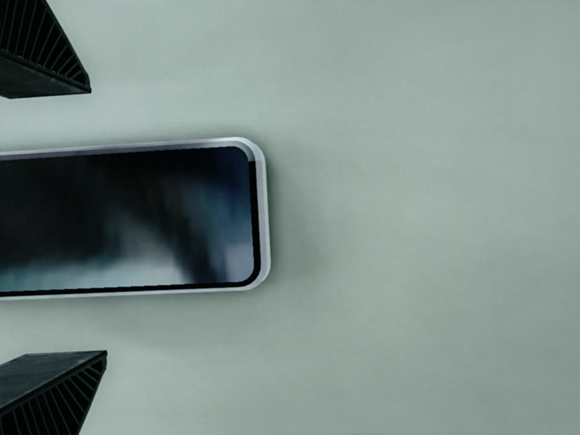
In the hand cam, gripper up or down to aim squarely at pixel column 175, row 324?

Down

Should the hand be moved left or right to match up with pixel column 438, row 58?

Right

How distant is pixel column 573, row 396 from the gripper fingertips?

~16.6 centimetres

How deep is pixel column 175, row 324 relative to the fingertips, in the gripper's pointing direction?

~1.6 centimetres

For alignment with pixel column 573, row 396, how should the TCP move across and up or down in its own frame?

15.7 centimetres right and 5.0 centimetres down

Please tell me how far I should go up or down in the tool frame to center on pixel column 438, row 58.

5.9 centimetres up

